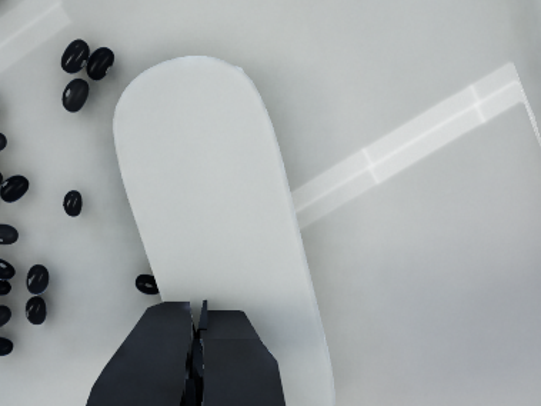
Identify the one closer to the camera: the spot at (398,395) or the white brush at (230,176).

The white brush at (230,176).

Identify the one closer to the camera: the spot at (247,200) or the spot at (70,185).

The spot at (247,200).

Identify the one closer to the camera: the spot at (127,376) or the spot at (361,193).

The spot at (127,376).

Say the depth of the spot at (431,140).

5.2 in.

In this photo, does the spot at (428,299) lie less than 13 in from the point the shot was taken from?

Yes.

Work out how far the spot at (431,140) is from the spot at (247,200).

2.3 in.

